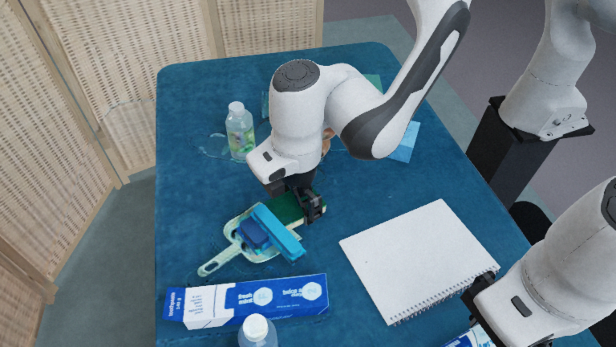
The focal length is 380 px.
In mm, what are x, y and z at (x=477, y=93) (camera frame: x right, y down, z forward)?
(1024, -482, 2319)

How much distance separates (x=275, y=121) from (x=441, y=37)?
26.1cm

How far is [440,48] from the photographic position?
1.722 ft

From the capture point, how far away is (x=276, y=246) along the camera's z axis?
734 millimetres

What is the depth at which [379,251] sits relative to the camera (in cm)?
76.0

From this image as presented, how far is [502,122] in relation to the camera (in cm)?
102.3

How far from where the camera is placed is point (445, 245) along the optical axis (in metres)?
0.77

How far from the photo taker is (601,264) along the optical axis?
316 mm

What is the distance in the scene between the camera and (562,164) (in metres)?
1.96

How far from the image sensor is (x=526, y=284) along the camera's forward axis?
0.40 metres

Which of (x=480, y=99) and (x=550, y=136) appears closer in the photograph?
(x=550, y=136)

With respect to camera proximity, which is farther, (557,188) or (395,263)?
(557,188)

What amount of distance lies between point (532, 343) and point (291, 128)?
39.6 cm

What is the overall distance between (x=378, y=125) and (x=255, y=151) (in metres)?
0.22

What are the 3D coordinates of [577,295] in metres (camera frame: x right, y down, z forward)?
(0.248, 0.112, 0.353)

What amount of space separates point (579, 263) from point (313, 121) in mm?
372

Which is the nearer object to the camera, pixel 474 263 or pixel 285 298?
pixel 285 298

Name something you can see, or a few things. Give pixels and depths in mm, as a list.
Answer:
- clear bottle (241, 136): 858 mm
- dark blue block (253, 234): 741 mm
- bright blue block (269, 224): 734 mm
- spiral notebook (419, 240): 776 mm
- green dustpan (233, 235): 780 mm
- toothpaste box (264, 299): 661 mm
